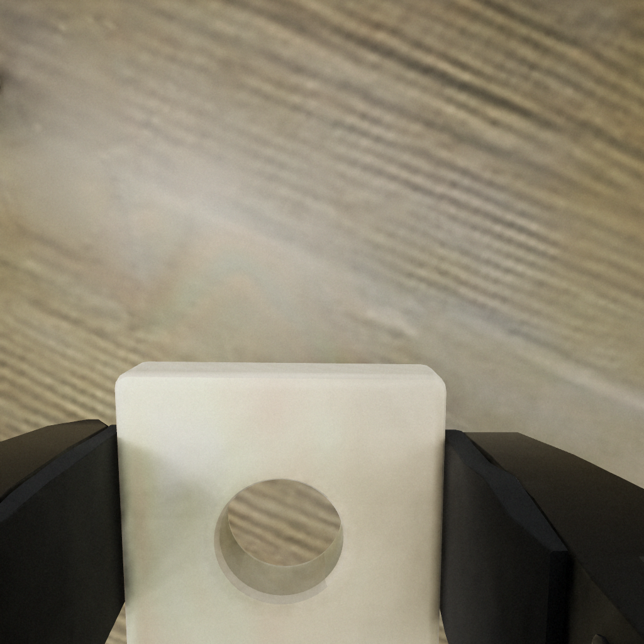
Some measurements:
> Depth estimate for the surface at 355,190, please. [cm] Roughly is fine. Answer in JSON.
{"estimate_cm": 15}
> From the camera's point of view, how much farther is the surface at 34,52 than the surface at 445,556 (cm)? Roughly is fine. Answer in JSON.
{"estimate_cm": 8}
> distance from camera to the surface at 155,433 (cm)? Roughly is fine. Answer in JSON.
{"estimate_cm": 7}
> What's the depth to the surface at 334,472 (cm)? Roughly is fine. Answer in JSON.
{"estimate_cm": 7}
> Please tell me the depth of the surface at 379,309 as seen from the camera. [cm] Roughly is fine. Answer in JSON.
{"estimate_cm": 15}
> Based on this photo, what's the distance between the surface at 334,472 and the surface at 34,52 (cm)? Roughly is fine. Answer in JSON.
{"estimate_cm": 15}
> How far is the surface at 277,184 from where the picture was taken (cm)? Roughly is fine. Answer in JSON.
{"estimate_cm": 15}
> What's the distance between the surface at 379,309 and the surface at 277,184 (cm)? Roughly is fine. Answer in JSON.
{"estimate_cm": 5}
